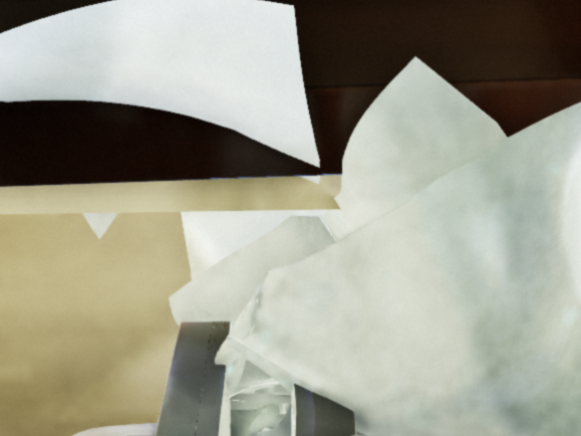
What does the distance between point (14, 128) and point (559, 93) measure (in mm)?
61

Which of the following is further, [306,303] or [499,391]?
[306,303]

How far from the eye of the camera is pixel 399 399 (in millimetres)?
132

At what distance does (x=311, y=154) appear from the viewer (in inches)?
5.30

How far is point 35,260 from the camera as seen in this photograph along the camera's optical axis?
23.9cm

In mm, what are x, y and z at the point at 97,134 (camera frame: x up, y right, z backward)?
(9, -22, -135)

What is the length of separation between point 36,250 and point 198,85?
121mm

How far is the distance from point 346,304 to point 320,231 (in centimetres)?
3.7

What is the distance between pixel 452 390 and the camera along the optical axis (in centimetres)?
12.4

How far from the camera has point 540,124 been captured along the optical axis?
0.351 ft

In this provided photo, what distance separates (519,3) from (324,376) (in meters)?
0.051

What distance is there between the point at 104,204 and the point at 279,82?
0.037m

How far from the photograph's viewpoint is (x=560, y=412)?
0.377 ft

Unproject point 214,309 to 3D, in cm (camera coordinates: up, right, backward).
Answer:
(-1.5, -1.2, -18.9)

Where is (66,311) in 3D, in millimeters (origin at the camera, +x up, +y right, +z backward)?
(-19, -46, -248)

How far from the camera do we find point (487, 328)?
116mm

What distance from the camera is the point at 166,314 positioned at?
248 mm

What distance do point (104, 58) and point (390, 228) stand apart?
0.117 ft

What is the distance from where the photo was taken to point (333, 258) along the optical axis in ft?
0.460
